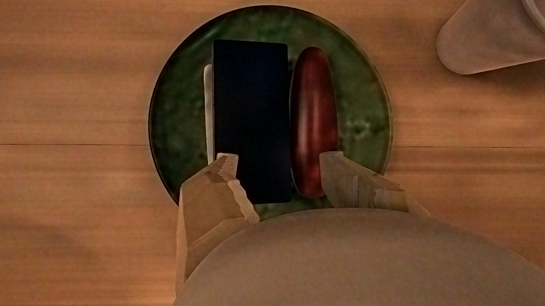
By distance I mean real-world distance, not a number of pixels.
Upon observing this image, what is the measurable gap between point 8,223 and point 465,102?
1.487 ft

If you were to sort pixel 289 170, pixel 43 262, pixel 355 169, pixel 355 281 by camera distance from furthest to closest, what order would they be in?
pixel 43 262 > pixel 289 170 > pixel 355 169 > pixel 355 281

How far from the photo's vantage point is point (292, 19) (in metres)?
0.27

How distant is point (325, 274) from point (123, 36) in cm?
32.5

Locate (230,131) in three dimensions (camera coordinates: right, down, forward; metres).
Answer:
(-0.031, -0.016, 0.240)

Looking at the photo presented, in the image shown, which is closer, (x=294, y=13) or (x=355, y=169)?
(x=355, y=169)

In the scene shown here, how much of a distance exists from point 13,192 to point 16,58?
12.6 cm

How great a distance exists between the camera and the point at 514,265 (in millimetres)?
53

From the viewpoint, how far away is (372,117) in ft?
0.93

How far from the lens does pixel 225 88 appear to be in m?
0.24

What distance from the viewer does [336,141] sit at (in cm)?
27.2

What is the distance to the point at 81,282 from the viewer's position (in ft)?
0.98

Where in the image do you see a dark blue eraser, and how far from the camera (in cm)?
(256, 139), 24.4 cm

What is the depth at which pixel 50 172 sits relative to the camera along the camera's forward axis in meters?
0.30

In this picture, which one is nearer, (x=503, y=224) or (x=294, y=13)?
(x=294, y=13)

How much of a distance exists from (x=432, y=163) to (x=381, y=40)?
0.436ft

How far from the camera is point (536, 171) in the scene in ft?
1.05

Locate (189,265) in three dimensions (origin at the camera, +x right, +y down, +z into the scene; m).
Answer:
(-0.024, 0.033, 0.094)
